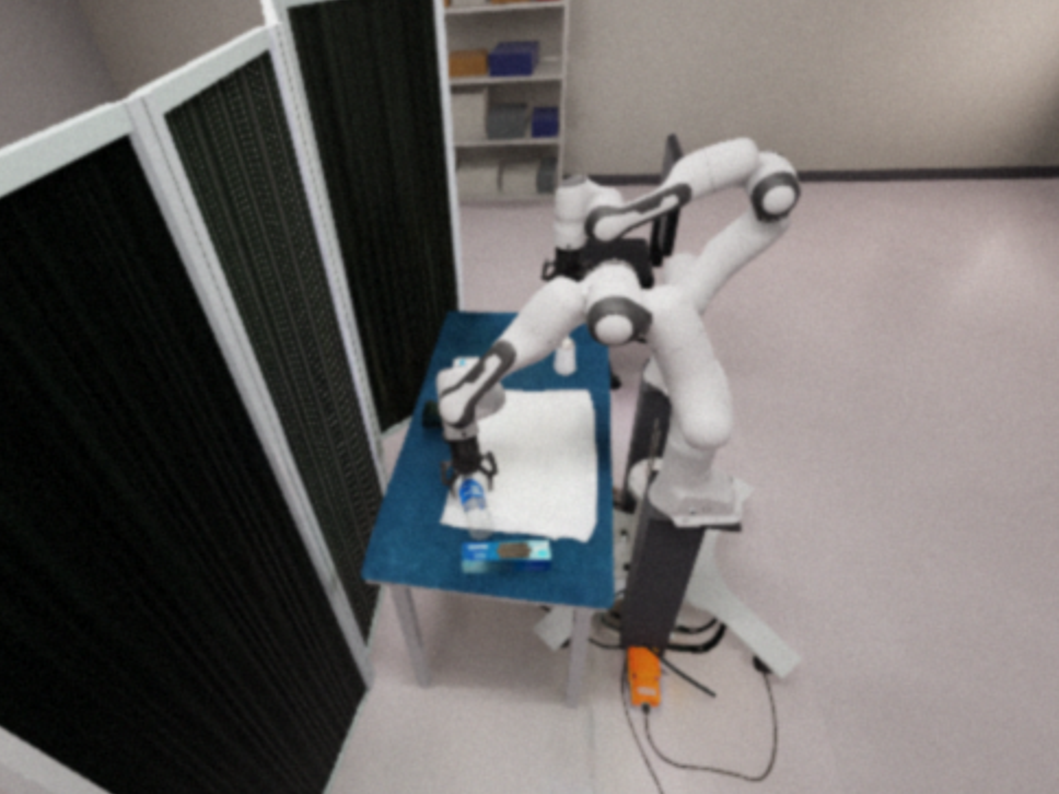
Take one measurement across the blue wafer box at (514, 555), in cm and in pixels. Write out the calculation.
Physical size ≈ 20.9 cm
Edge pixels: (461, 558), (550, 554)
Apparent size = √((550 - 461)² + (558 - 554)²) = 89 px
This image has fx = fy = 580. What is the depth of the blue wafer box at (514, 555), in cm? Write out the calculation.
Distance = focal length · physical size / apparent size = 580 · 20.9 / 89 = 136.2 cm
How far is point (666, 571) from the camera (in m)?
1.62
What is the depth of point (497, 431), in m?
1.74
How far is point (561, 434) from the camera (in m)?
1.72
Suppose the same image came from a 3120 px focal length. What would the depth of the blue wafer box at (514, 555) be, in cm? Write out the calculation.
Distance = focal length · physical size / apparent size = 3120 · 20.9 / 89 = 732.7 cm
